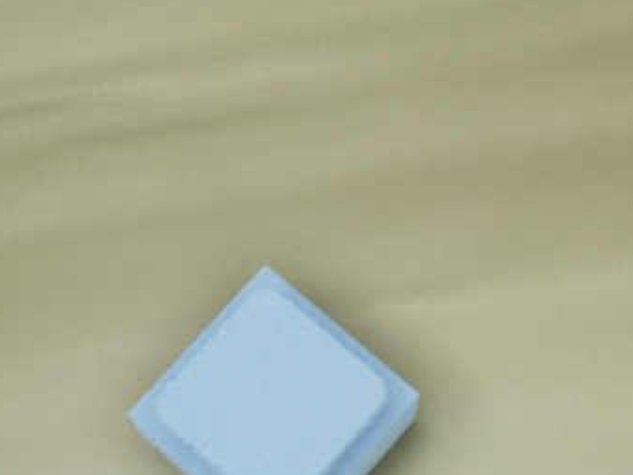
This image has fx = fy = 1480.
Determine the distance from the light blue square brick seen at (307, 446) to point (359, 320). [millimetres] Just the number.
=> 36
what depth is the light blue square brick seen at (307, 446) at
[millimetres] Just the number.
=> 218
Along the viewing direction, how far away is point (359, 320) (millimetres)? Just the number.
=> 248
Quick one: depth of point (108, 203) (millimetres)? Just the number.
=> 256
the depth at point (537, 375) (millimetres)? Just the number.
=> 244
